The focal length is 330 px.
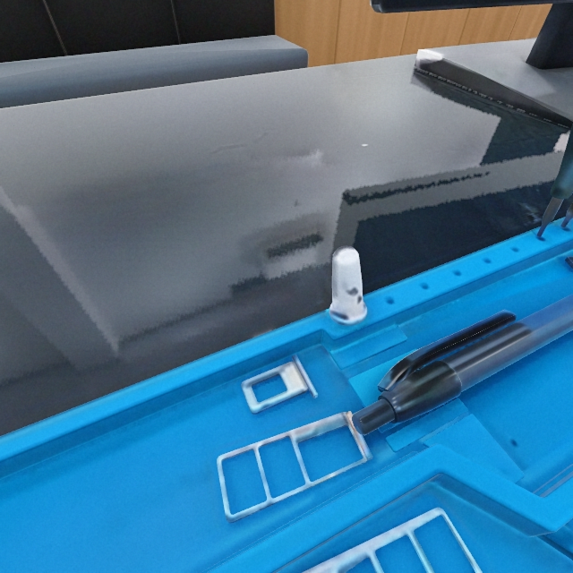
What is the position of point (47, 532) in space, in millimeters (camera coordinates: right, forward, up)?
(-54, 75, -56)

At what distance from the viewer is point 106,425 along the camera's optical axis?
0.09 meters

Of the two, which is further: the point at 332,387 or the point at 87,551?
the point at 332,387

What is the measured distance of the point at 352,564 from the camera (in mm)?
69

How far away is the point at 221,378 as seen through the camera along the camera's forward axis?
0.10 metres

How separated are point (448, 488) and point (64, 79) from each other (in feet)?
6.11

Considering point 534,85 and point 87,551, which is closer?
point 87,551

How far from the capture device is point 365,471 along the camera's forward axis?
8.3 cm

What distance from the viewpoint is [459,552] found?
0.237 feet

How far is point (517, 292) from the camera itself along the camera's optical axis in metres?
0.12

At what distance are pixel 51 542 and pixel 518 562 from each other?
10.3 centimetres

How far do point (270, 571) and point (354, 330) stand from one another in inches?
2.41

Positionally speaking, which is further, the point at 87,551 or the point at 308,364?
the point at 308,364

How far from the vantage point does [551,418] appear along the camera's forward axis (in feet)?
0.30

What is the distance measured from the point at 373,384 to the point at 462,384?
2.3 cm

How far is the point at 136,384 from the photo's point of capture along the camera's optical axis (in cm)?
9.0

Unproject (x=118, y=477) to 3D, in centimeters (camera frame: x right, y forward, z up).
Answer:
(-4.2, 8.2, -4.8)
